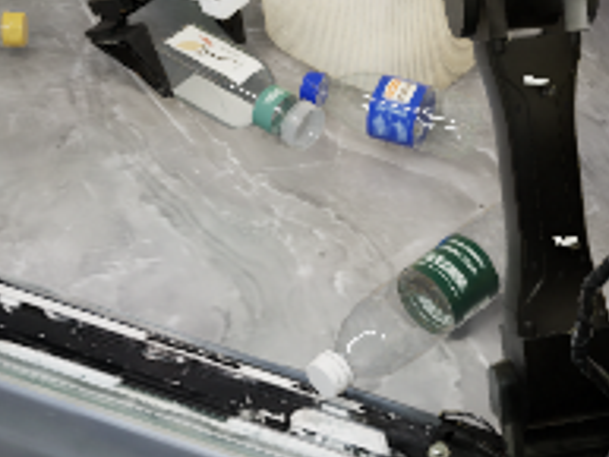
What is the distance between the camera and the clear plastic bottle at (219,64)?
A. 1.51 m
B. 0.70 m
A. 1.51 m
Can you estimate how far pixel (67,449) is from the clear plastic bottle at (219,64)?
A. 1.14 m
B. 0.38 m
C. 0.66 m
B. 0.38 m
How far into the scene is pixel (67,449), counting from the camera?
A. 0.63 m
B. 1.28 m
B. 1.28 m
How far away does pixel (17,300) sit from the point where this was shot?
A. 4.26 m
B. 2.44 m
C. 0.79 m
D. 1.39 m
D. 1.39 m
In three-dimensional space, how far apart are pixel (17,300) and pixel (481,127)?
A. 0.42 m
B. 0.27 m
A. 0.42 m
Find the real distance, not the image one, between pixel (89,156) and pixel (490,174).
A. 0.34 m
B. 0.50 m
A. 0.34 m
